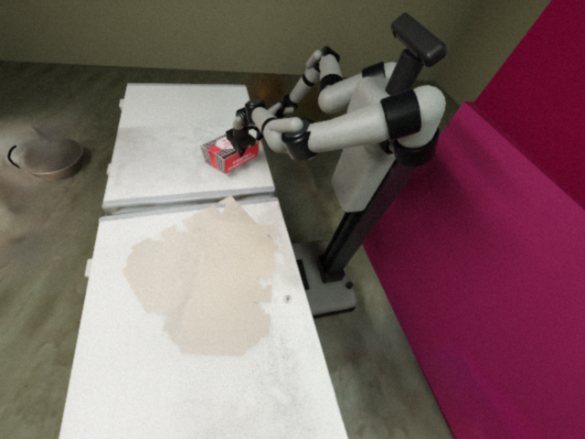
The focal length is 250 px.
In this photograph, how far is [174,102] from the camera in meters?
1.310

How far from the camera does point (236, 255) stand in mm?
861

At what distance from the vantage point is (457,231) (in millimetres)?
1176

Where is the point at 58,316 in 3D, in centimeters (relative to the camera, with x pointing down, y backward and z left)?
(54.4, -141.9, 130.5)

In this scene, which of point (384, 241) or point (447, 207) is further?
point (384, 241)

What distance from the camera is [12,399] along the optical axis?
1.198 m

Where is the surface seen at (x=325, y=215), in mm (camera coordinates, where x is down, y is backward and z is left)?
(-34, -2124, -279)

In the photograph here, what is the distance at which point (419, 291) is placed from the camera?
146.7cm

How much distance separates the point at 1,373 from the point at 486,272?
2.314 m

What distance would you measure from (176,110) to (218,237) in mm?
793

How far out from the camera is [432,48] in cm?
50.0

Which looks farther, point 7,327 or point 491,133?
point 7,327

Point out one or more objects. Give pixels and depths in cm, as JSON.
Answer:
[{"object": "irregular beige sheet", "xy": [240, 253], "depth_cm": 86.8}]

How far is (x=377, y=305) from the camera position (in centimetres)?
173.5

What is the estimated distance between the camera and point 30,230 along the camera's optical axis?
1.678 meters

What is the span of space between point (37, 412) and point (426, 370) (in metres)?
2.005

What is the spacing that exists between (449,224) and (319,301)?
2.608 feet

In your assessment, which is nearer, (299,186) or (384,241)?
(384,241)
